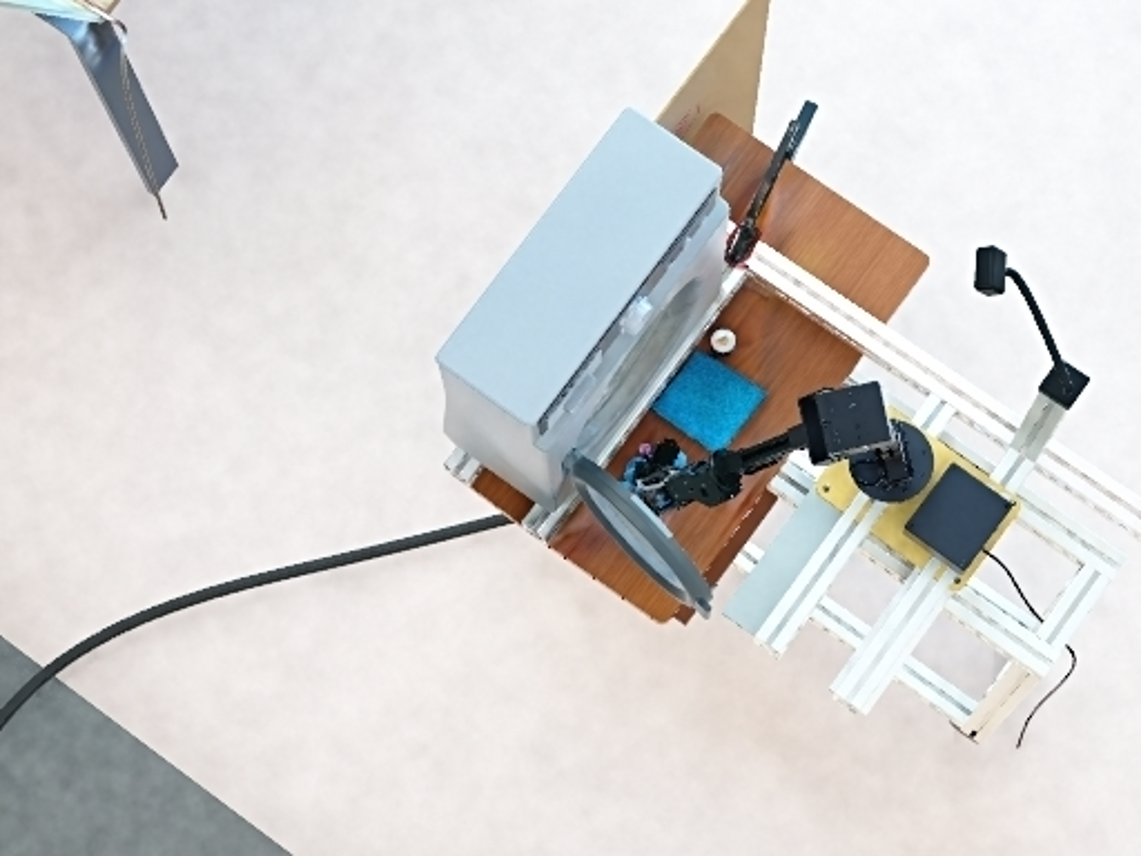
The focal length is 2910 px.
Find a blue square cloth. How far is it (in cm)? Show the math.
Location: (709, 397)
Edge pixels: (677, 376), (741, 425)
Size in pixels = √((741 - 677)² + (425 - 376)²) = 81 px
Physical size ≈ 10.2 cm
Distance from the camera = focal length × physical size / size in pixels = 2910 × 10.2 / 81 = 366.4 cm
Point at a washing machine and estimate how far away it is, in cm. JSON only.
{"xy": [527, 348], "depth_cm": 320.3}
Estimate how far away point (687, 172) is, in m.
3.25
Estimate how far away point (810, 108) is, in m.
3.81
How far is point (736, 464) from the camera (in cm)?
335.4
